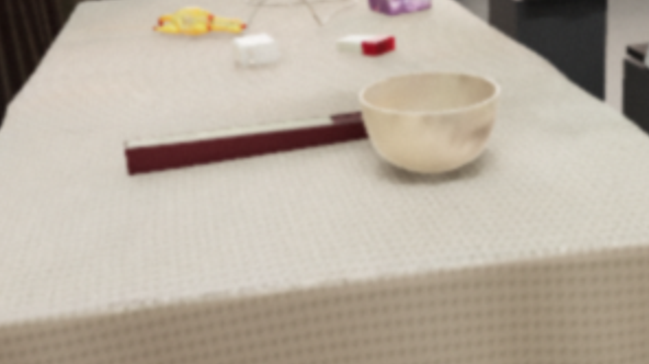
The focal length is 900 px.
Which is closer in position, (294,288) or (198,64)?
(294,288)

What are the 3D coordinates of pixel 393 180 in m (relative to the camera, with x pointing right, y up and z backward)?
(0.057, 0.001, -0.750)

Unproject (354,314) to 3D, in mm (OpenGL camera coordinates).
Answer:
(20, -89, -615)

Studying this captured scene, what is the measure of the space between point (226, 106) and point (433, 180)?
12.44 inches

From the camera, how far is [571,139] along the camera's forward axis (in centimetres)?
80.6

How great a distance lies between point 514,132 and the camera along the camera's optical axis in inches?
32.76

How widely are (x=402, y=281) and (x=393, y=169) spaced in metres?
0.179

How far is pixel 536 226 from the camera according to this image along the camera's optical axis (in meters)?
0.653

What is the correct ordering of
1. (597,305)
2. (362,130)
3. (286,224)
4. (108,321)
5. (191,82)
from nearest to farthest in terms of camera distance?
(108,321)
(597,305)
(286,224)
(362,130)
(191,82)

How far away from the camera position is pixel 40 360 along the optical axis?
598 millimetres

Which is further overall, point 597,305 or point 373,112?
point 373,112

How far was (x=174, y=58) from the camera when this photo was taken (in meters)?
1.200

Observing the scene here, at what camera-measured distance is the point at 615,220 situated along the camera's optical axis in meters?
0.654

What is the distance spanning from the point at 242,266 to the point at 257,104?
37.6 centimetres

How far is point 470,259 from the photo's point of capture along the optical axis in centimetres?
61.6

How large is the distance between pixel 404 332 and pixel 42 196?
1.150 feet

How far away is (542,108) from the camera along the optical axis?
887 millimetres
